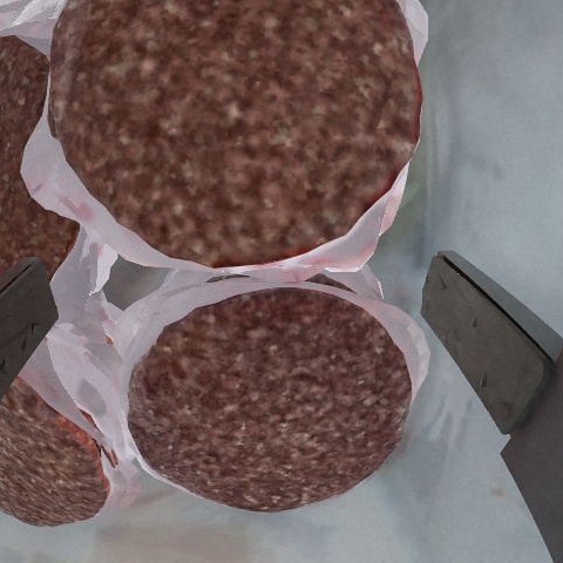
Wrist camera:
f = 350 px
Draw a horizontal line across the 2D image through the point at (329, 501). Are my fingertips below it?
No.
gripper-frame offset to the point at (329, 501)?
About 5.2 cm right, 16.0 cm down and 3.2 cm forward.
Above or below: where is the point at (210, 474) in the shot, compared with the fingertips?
In the shot, the point at (210, 474) is below the fingertips.
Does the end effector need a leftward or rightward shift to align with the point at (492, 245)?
Hmm, right.
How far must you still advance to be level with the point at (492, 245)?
The point at (492, 245) is 3.6 cm ahead.
